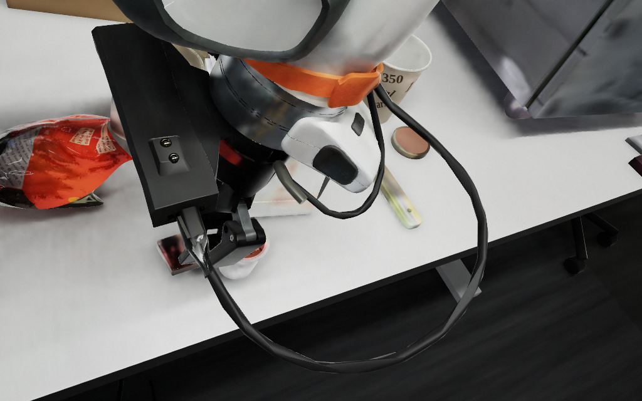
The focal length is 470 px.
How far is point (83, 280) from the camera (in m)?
0.448
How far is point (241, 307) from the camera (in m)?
0.471
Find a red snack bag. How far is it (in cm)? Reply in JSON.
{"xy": [71, 150], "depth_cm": 43.6}
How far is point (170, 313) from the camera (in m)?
0.450
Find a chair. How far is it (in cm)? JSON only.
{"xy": [577, 267], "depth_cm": 160.5}
